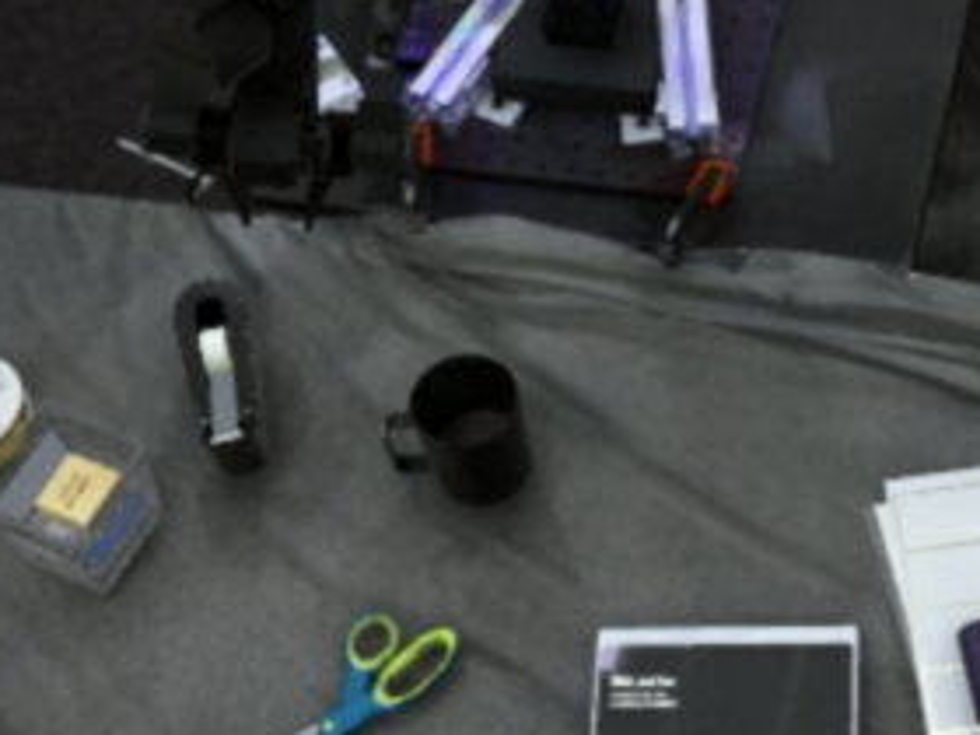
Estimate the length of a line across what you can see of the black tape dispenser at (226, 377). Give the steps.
True size ~ 16.2 cm
Opposite edges: (203, 280), (250, 472)
Size in the image = sqrt((250 - 203)**2 + (472 - 280)**2) = 198 px
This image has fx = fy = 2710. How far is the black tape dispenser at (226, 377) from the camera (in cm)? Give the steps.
Distance from the camera = focal length * true size / size in the image = 2710 * 16.2 / 198 = 221.7 cm
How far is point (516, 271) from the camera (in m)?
2.197
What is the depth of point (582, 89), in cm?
225.6
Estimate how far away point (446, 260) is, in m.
2.216
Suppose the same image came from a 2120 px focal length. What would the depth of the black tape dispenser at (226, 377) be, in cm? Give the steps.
Distance from the camera = focal length * true size / size in the image = 2120 * 16.2 / 198 = 173.5 cm
